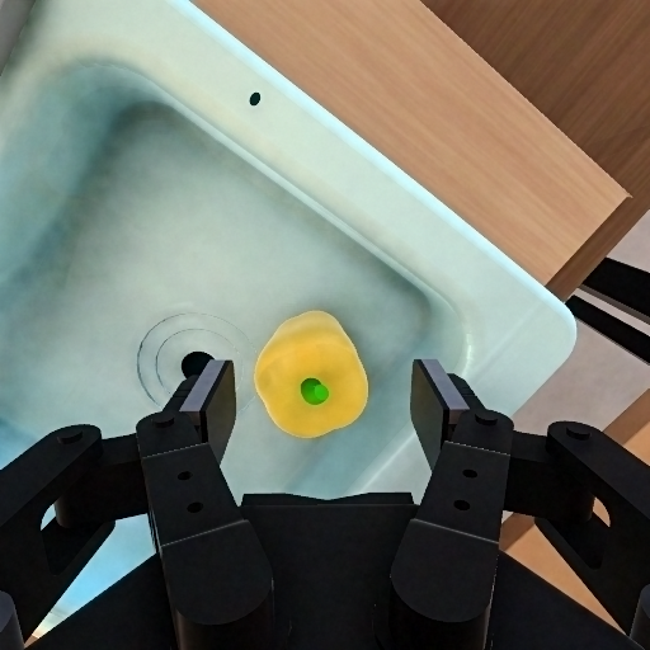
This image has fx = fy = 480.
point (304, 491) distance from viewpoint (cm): 23.8
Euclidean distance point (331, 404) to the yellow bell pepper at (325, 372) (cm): 1.4
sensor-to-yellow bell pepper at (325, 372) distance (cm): 17.8
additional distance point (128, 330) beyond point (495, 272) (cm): 6.3
